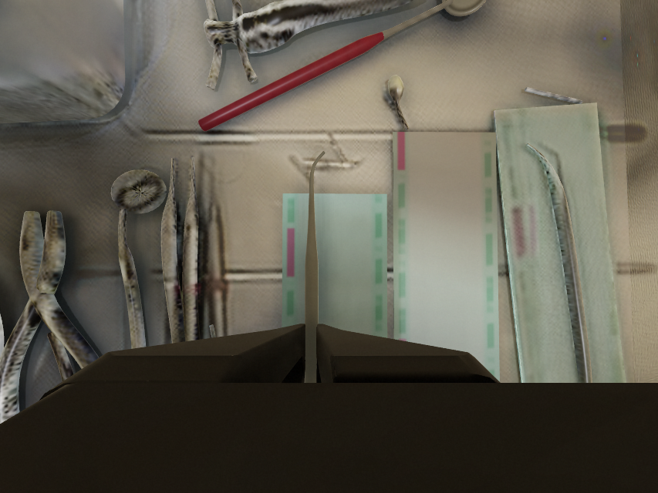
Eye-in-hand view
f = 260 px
Query: Report the depth value at the beige dental probe near <310, 366>.
A) 40.4 centimetres B) 9.9 centimetres C) 20.0 centimetres D) 4.9 centimetres
Result: B) 9.9 centimetres
Query: For this image, determine the depth of the steel dental pliers near <38, 284>.
A) 11.2 centimetres B) 5.5 centimetres
Result: A) 11.2 centimetres
Query: Along the viewing direction, how far away is the flat paper pouch near <453, 293>?
A) 7.6 centimetres B) 12.3 centimetres
Result: B) 12.3 centimetres
Query: am i right that the spot at pixel <532, 464> is further from camera than the pale green pouch near <532, 194>
A) Yes B) No
Result: B) No
